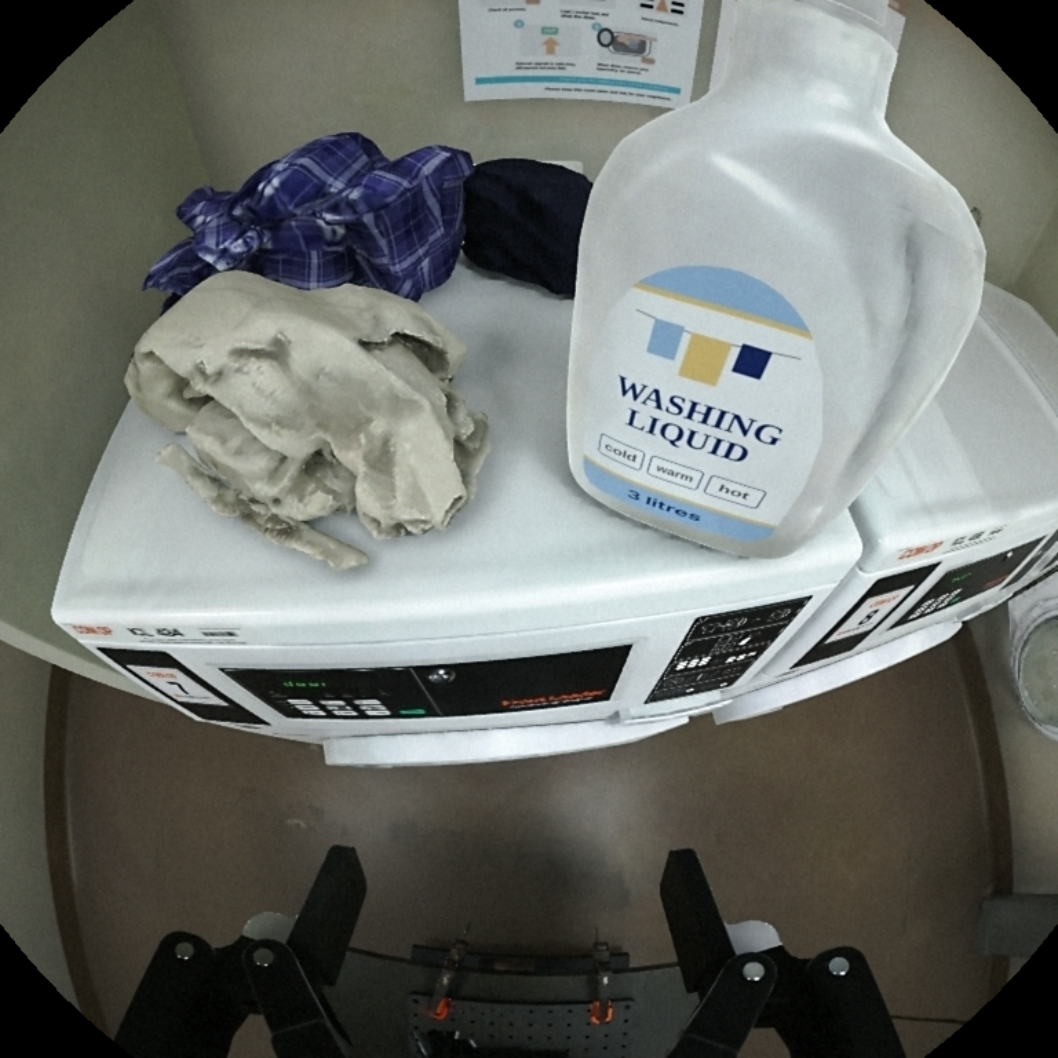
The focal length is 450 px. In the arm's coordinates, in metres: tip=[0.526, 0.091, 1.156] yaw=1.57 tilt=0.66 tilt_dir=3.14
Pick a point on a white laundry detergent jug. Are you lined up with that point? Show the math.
White laundry detergent jug: at (708, 266)
Going straight down, the gripper lands at: (528, 767)
Offset right in the picture ≈ 0.066 m
Offset up in the picture ≈ 0.165 m
Picture right, in the arm's axes = (cos(yaw), sin(yaw)) = (cos(1.57), sin(1.57)) = (0.001, 1.000)
Picture up, in the arm's axes = (-sin(yaw), cos(yaw)) = (-1.000, 0.001)
Move = offset right × picture right + offset up × picture up = 0.066 × (0.001, 1.000) + 0.165 × (-1.000, 0.001) = (-0.165, 0.066) m
Target = tip + move = (0.526, 0.091) + (-0.165, 0.066) = (0.361, 0.157) m
Length of the move = √((-0.165)² + 0.066²) = 0.178 m
Lined up (within 0.02 m)? 0.178 ≥ 0.02, so no
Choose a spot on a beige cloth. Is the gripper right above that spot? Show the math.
Beige cloth: at (248, 358)
Going straight down, the gripper lands at: (528, 767)
Offset right in the picture ≈ -0.155 m
Offset up in the picture ≈ 0.217 m
Picture right, in the arm's axes = (cos(yaw), sin(yaw)) = (cos(1.57), sin(1.57)) = (0.001, 1.000)
Picture up, in the arm's axes = (-sin(yaw), cos(yaw)) = (-1.000, 0.001)
Move = offset right × picture right + offset up × picture up = -0.155 × (0.001, 1.000) + 0.217 × (-1.000, 0.001) = (-0.217, -0.155) m
Target = tip + move = (0.526, 0.091) + (-0.217, -0.155) = (0.309, -0.064) m
Length of the move = √((-0.217)² + (-0.155)²) = 0.267 m
Lined up (within 0.02 m)? 0.267 ≥ 0.02, so no
